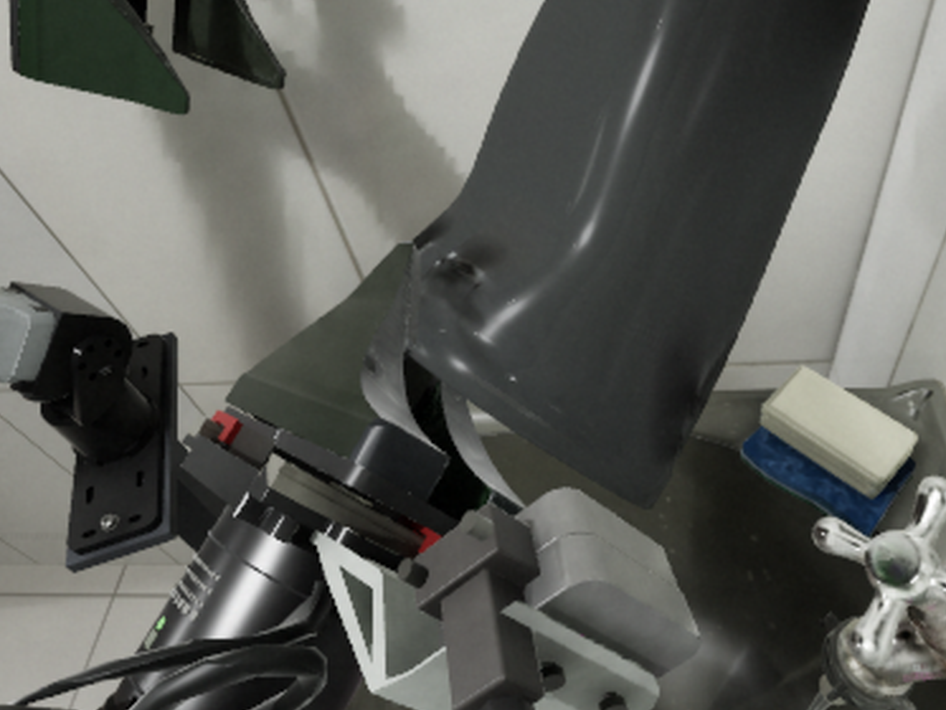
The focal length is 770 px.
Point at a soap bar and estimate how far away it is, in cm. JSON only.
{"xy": [861, 460], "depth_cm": 52.1}
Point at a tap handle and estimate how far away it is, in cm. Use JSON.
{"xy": [921, 579], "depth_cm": 21.7}
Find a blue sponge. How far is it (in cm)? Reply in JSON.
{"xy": [769, 457], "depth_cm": 55.7}
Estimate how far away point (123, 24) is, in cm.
38.2
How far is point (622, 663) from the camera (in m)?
0.15
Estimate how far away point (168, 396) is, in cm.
68.3
